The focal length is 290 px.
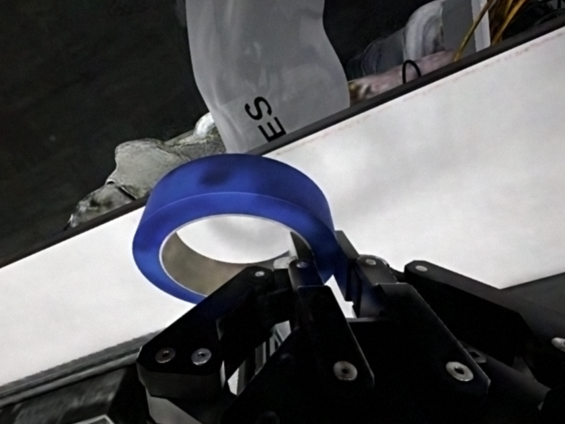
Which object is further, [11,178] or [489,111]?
[11,178]

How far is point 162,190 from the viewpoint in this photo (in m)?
0.13

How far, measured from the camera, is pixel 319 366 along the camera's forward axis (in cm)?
7.1

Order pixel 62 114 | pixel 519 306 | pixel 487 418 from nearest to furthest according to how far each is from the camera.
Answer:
pixel 487 418, pixel 519 306, pixel 62 114

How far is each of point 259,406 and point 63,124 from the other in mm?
1299

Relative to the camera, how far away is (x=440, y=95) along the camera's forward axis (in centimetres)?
22.2

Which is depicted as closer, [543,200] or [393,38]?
[543,200]

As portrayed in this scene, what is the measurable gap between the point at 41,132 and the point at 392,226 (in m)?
1.29

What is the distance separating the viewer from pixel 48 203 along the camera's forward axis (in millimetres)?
1135

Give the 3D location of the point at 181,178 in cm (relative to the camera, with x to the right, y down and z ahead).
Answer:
(-4.5, -1.5, 12.6)

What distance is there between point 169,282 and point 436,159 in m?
0.22

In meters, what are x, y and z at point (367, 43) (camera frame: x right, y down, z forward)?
(0.281, -0.566, 0.981)

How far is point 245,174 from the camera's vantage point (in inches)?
4.80

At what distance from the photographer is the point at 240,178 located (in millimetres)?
120

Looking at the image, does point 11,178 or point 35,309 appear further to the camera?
point 11,178

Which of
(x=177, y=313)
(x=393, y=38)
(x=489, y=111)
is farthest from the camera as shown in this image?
(x=393, y=38)

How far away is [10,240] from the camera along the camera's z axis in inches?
46.94

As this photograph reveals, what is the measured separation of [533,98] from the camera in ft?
0.75

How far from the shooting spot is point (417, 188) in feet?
0.83

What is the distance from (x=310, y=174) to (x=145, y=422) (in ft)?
0.90

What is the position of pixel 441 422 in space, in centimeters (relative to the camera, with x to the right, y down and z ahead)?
(3.3, 4.4, 6.6)

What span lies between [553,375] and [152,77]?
1.16 meters

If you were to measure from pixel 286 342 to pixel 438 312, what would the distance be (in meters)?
0.07
